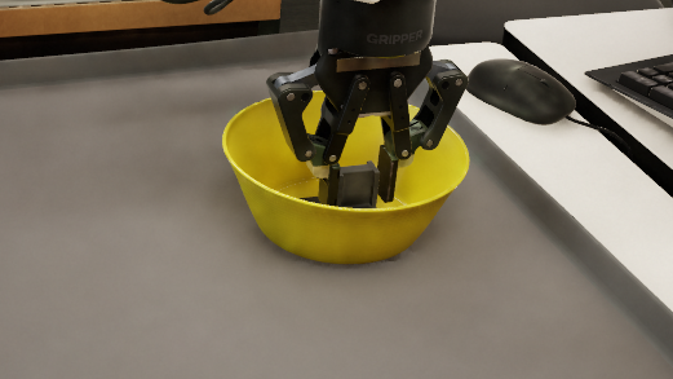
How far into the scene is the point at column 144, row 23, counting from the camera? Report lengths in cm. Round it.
Around 135cm.
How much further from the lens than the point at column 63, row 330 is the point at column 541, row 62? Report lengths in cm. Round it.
Around 41cm.
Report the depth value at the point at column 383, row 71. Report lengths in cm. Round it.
Around 87cm.
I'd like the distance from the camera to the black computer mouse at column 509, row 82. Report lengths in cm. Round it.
Around 116cm.
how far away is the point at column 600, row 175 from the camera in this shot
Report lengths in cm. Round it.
Around 108cm.
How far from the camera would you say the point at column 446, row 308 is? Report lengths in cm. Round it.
Around 89cm.
